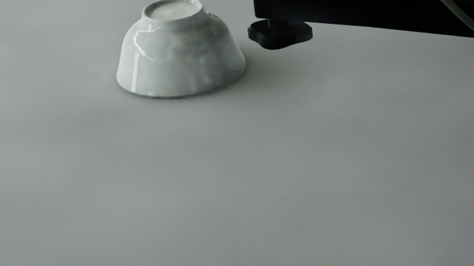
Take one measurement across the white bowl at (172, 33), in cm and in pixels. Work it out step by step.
True span ≈ 11.2 cm
Opposite edges: (121, 47), (238, 47)
Span in pixels = 238 − 121 = 117 px
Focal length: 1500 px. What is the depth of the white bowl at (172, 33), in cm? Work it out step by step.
Depth = focal length × true span / span in pixels = 1500 × 11.2 / 117 = 143.6 cm
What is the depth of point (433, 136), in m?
1.277
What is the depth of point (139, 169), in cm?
128.7
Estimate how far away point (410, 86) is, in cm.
137.2
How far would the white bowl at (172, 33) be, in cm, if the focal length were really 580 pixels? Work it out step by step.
Depth = focal length × true span / span in pixels = 580 × 11.2 / 117 = 55.5 cm
